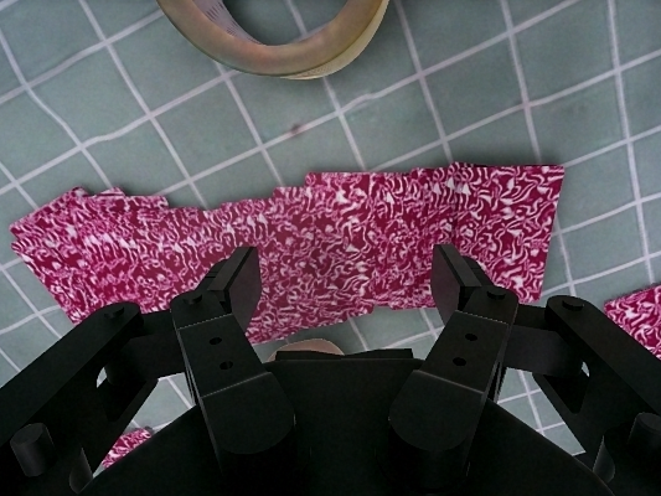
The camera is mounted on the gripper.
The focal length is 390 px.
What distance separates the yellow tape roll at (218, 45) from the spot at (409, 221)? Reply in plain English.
Measured point to point, the yellow tape roll at (218, 45) and the spot at (409, 221) are 13.4 cm apart.

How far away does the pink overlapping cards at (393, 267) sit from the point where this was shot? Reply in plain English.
From where the picture was taken, the pink overlapping cards at (393, 267) is about 24.3 cm away.

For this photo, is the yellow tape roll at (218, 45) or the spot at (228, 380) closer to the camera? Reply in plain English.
Measured from the camera, the closer of the yellow tape roll at (218, 45) and the spot at (228, 380) is the spot at (228, 380).

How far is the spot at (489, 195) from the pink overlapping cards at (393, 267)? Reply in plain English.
The pink overlapping cards at (393, 267) lies at a distance from the spot at (489, 195) of about 7.1 cm.

